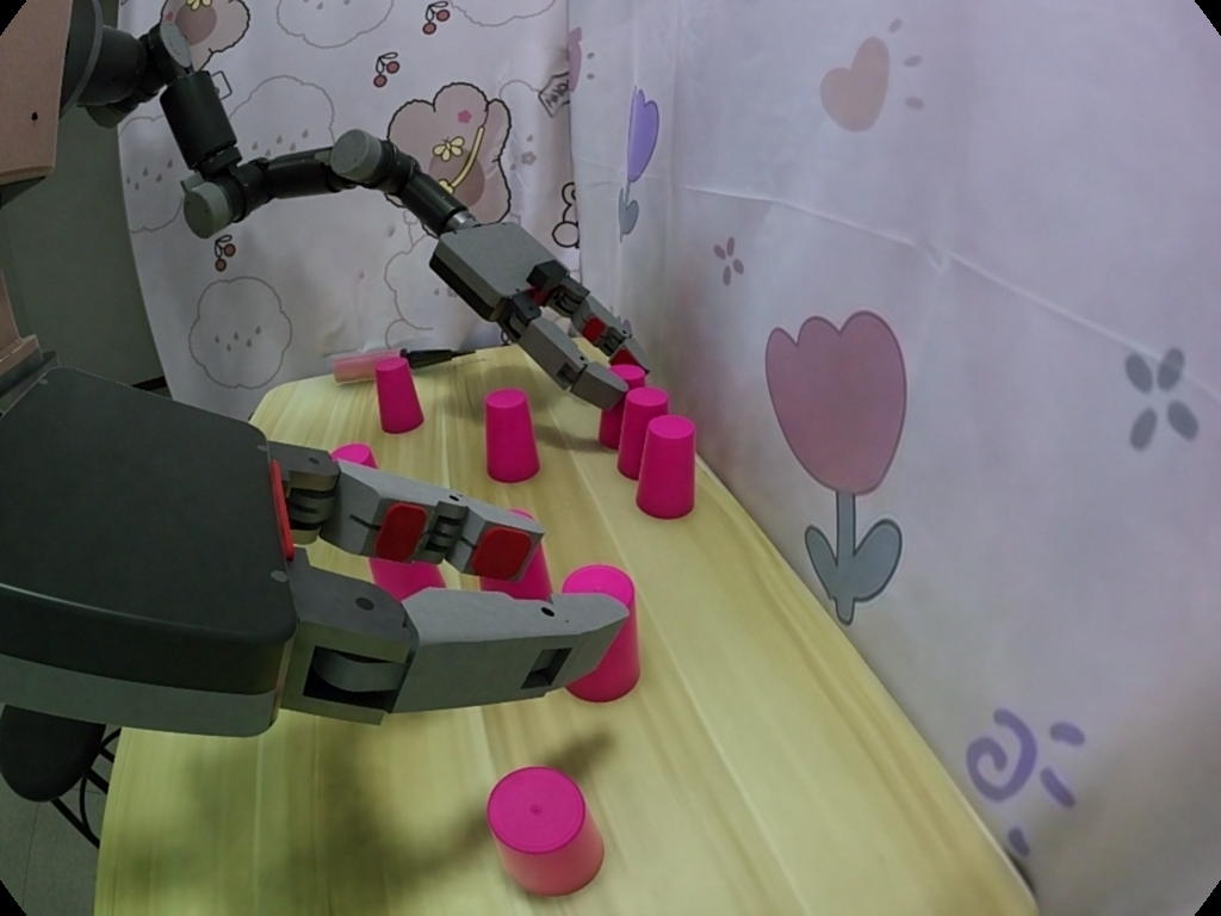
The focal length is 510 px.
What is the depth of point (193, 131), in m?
0.41
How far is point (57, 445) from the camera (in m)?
0.09
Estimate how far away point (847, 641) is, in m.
0.35
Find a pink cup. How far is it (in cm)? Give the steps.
Position in the image: (503, 435)
Opposite edges: (509, 388), (514, 482)
Span in the image = √((514 − 509)² + (482 − 388)²) = 94 px
Real span ≈ 9.8 cm
Depth = focal length × real span / span in the image = 510 × 9.8 / 94 = 53.2 cm
